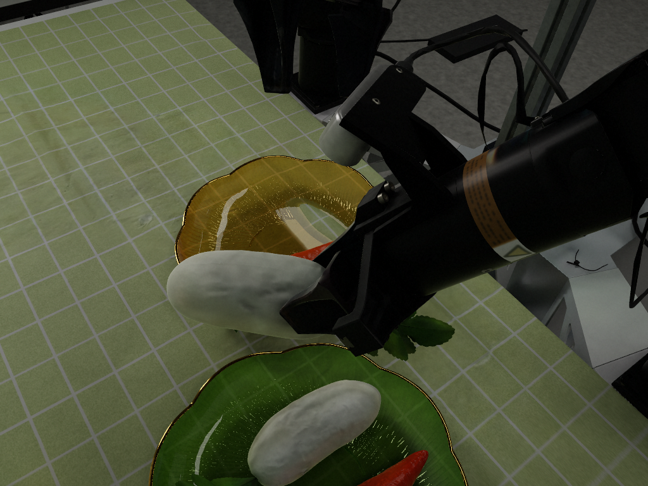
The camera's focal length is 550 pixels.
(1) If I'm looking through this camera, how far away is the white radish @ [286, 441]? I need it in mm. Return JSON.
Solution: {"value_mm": 433}
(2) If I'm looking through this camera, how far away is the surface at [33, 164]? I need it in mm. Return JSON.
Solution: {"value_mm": 691}
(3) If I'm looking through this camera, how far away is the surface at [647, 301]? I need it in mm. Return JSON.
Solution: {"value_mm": 1188}
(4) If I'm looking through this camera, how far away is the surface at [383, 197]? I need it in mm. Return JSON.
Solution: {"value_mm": 298}
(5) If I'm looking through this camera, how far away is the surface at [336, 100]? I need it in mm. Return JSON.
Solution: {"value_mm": 819}
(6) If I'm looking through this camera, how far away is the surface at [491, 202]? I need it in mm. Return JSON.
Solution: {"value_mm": 256}
